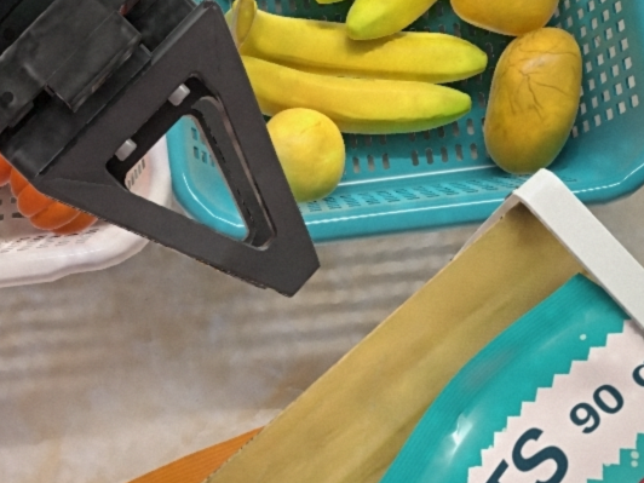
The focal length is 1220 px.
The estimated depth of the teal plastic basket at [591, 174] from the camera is 65.8cm.
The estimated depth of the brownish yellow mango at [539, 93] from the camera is 68.6cm.
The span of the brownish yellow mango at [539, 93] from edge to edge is 5.0cm.
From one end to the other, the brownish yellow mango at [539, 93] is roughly 8.5cm.
